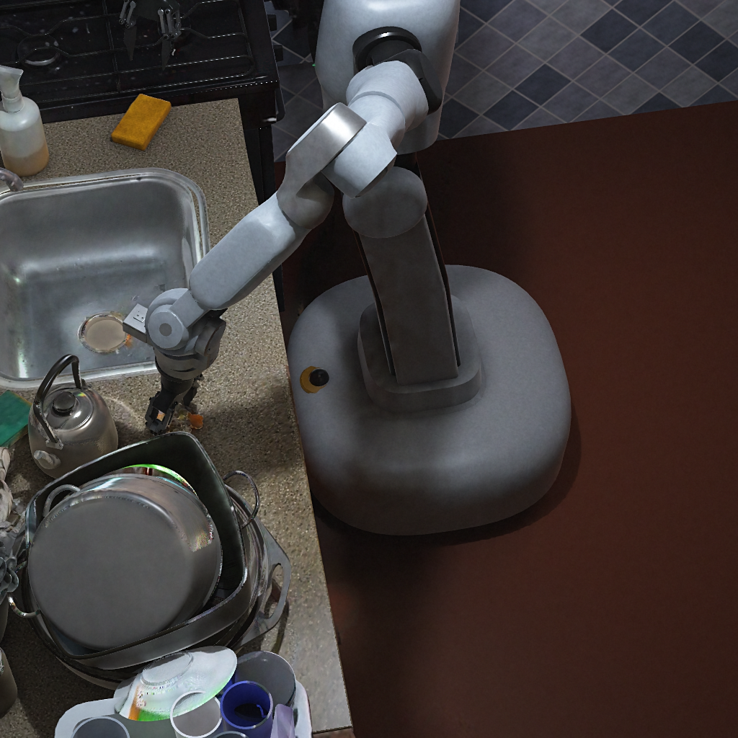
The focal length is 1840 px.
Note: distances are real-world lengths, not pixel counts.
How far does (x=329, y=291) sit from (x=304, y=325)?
10.7cm

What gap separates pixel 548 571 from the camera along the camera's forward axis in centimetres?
371.9

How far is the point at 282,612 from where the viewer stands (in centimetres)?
257.7

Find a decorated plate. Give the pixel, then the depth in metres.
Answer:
(149,704), 2.407 metres

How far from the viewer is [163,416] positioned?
2846mm

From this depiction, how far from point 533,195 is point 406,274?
1089mm

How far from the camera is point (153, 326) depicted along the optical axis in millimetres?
2552

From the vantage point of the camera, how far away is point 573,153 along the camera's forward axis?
439.3 centimetres

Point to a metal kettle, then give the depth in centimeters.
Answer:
(53, 458), 272.4 centimeters

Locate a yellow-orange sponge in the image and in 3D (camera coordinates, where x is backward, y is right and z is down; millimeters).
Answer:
[127, 133], at (-3184, -417, -407)

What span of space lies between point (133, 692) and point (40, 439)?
1.528 feet

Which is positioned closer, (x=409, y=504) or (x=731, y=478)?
(x=409, y=504)

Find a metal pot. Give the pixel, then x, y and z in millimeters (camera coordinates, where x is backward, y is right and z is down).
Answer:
(125,554), at (-2493, -330, 251)

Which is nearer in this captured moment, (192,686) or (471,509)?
(192,686)

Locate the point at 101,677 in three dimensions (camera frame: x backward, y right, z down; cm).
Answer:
(-251.8, -36.6, 42.2)

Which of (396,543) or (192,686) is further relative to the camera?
(396,543)

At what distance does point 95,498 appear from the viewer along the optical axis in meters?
2.50

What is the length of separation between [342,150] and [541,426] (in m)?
1.34

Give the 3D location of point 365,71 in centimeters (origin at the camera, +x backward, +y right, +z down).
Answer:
(-270.4, -0.6, -43.7)

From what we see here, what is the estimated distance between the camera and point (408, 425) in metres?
3.61

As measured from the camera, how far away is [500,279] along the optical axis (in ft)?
12.62
